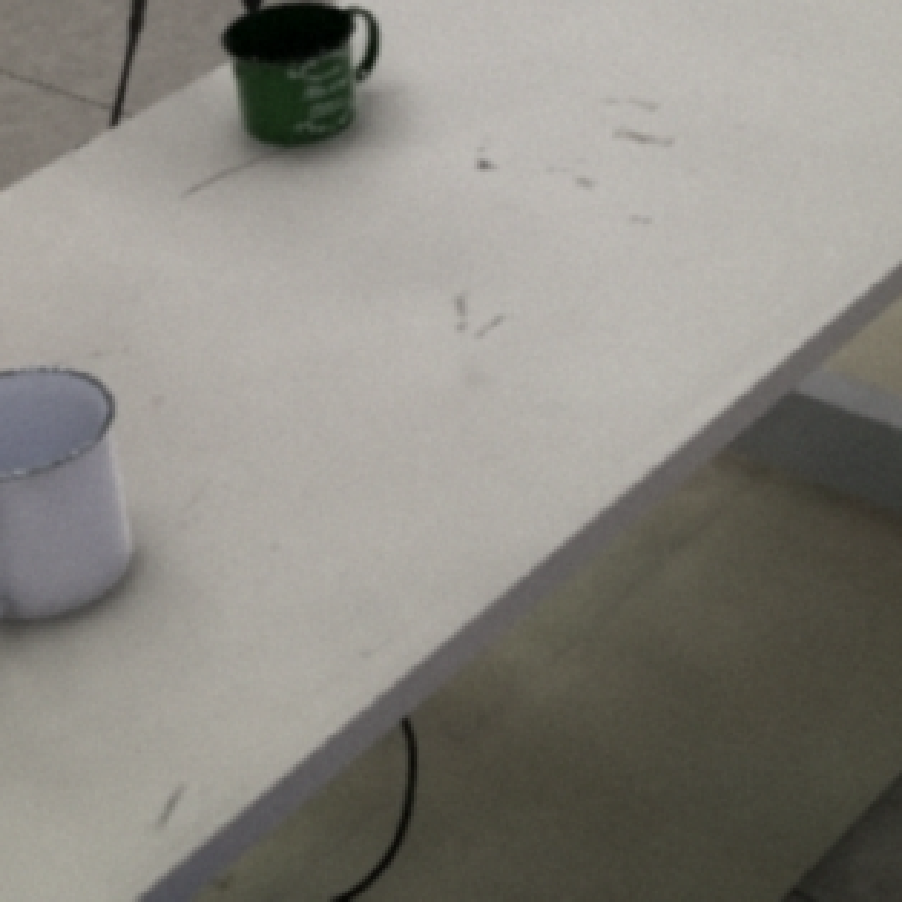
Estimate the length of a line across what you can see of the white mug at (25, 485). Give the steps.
Real span ≈ 14.0 cm
Edge pixels: (9, 370), (45, 614)
Span in the image = sqrt((45 - 9)^2 + (614 - 370)^2) = 247 px
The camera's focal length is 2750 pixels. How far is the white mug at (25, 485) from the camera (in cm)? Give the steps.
Depth = focal length * real span / span in the image = 2750 * 14.0 / 247 = 155.9 cm
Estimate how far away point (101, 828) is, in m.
1.36
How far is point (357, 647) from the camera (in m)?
1.47
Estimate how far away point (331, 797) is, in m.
2.21
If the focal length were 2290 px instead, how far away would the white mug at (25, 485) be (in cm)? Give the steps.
Depth = focal length * real span / span in the image = 2290 * 14.0 / 247 = 129.8 cm
